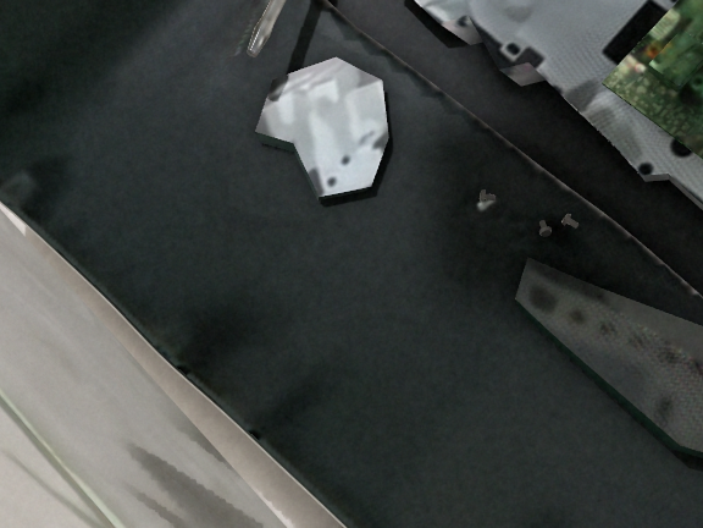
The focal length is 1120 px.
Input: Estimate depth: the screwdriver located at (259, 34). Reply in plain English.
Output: About 20.4 in.
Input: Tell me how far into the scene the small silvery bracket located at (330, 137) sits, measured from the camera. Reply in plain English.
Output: Roughly 20.6 in from the viewpoint.
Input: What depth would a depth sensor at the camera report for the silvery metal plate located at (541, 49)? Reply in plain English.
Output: Looks like 20.3 in.
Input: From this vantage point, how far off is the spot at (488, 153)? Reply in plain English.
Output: About 20.1 in.
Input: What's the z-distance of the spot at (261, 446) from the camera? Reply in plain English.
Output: About 19.5 in from the camera.
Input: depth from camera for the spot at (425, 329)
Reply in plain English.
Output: 19.5 in.
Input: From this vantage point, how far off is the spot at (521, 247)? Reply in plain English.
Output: I'd estimate 19.5 in.
